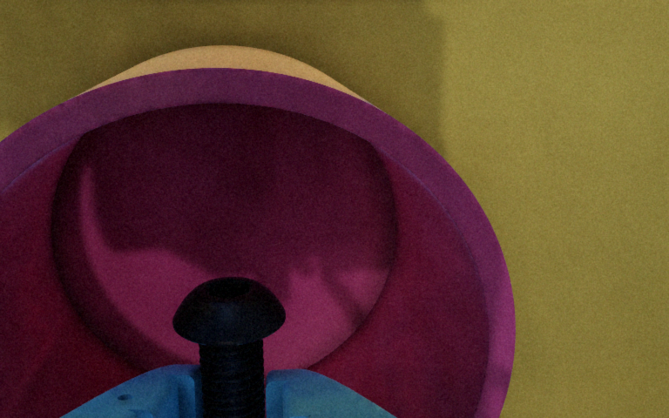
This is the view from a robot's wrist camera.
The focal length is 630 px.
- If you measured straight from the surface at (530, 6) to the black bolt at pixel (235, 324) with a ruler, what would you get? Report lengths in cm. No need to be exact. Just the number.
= 10
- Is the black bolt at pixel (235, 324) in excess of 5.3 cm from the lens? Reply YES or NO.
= YES
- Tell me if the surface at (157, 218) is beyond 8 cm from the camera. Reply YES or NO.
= YES
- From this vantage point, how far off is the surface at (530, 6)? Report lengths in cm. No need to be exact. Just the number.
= 13
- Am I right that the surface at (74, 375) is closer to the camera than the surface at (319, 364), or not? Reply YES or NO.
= YES
